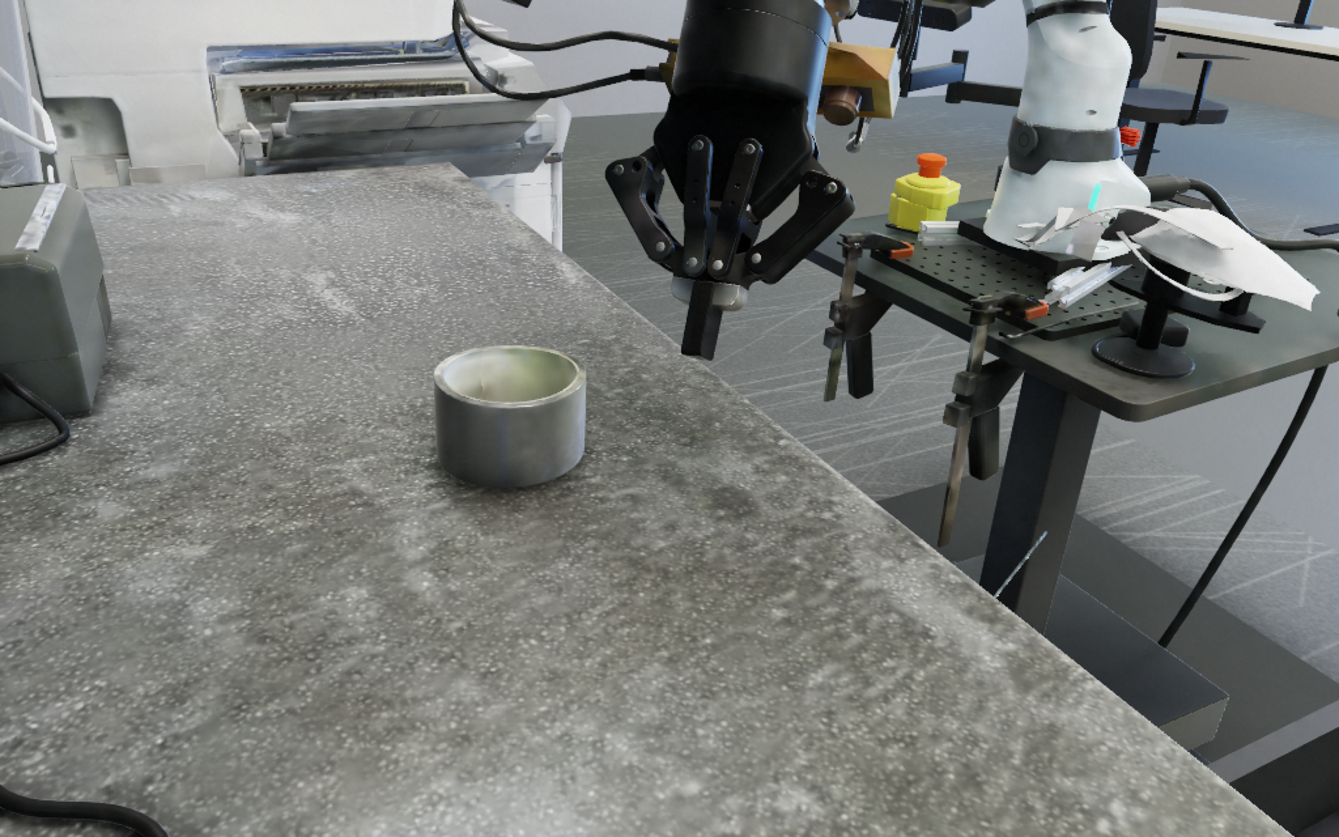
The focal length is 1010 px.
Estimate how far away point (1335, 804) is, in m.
0.567
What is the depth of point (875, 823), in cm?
35.8
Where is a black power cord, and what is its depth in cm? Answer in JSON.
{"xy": [29, 810], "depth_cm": 34.1}
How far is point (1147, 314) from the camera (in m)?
1.012
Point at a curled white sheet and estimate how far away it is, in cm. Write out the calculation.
Location: (1240, 254)
Edge pixels: (1057, 210), (1315, 287)
Size in pixels = sqrt((1315 - 1057)**2 + (287 - 210)**2) = 269 px
Real size ~ 25.4 cm
Depth = focal length * real size / size in pixels = 1010 * 25.4 / 269 = 95.4 cm
